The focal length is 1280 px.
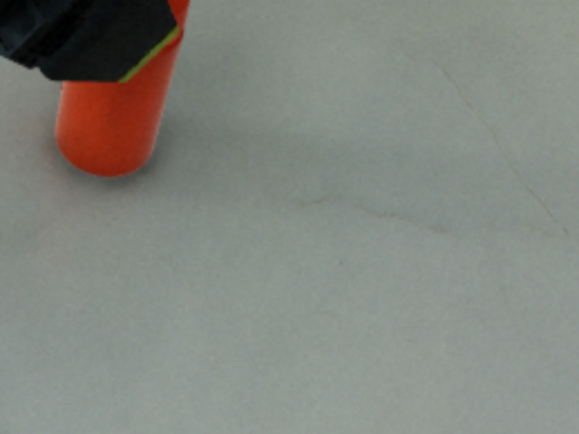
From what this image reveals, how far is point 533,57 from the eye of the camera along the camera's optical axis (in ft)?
2.629

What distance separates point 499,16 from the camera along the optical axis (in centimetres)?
81.8

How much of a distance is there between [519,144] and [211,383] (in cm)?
25.6

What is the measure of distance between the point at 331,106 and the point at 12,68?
18.1 cm

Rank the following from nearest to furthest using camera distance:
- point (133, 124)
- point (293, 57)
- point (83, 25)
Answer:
point (83, 25) → point (133, 124) → point (293, 57)

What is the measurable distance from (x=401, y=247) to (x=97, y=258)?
162 mm

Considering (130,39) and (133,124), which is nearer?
(130,39)

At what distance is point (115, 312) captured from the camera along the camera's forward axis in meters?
0.609

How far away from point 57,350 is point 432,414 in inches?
7.09

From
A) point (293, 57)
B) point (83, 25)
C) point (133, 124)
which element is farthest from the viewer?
point (293, 57)

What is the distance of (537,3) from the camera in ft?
2.743

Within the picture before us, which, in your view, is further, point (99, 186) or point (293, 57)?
point (293, 57)

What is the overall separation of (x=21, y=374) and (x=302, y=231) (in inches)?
6.71

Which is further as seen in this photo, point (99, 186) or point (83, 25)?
point (99, 186)

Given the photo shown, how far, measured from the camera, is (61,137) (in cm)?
64.6

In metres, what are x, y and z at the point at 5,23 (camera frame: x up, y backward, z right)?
(0.076, -0.499, -0.112)

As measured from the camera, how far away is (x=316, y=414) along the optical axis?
602 mm

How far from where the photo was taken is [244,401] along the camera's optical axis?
23.50 inches

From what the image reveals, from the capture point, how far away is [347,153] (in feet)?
2.334

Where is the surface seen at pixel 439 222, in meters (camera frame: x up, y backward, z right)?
(-0.003, -0.696, 0.080)

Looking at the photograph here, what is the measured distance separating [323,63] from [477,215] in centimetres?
12.9

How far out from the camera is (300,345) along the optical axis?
624 mm

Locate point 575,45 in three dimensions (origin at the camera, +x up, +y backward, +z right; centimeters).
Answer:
(10.8, -81.8, 18.0)
